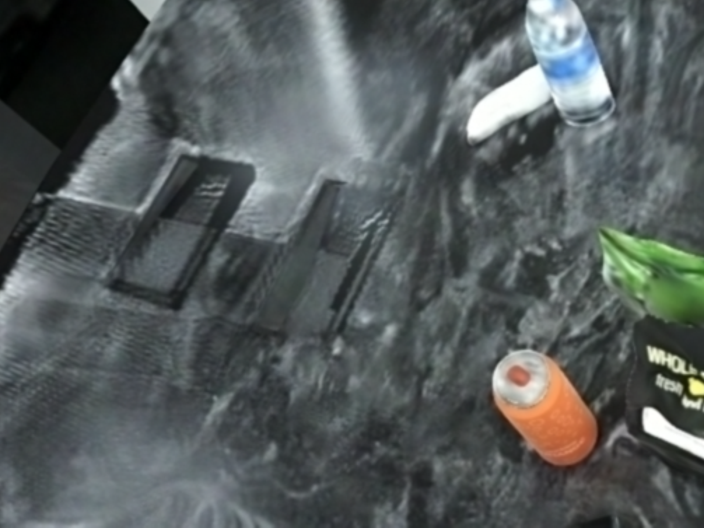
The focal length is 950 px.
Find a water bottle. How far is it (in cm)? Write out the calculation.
Pixel: (563, 49)
Endpoints: (540, 68), (594, 47)
Apparent span = √((594 - 540)² + (68 - 47)²) = 58 px
Physical span ≈ 6.6 cm
Distance from the camera = focal length × physical span / apparent span = 950 × 6.6 / 58 = 108.1 cm
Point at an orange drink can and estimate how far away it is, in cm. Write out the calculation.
Pixel: (526, 399)
Endpoints: (516, 429), (572, 385)
Apparent span = √((572 - 516)² + (429 - 385)²) = 71 px
Physical span ≈ 6.5 cm
Distance from the camera = focal length × physical span / apparent span = 950 × 6.5 / 71 = 87.0 cm
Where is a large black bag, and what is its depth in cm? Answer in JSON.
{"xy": [676, 409], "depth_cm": 83.3}
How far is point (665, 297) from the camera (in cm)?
87.2
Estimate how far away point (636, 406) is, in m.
0.866
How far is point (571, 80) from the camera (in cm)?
109.2
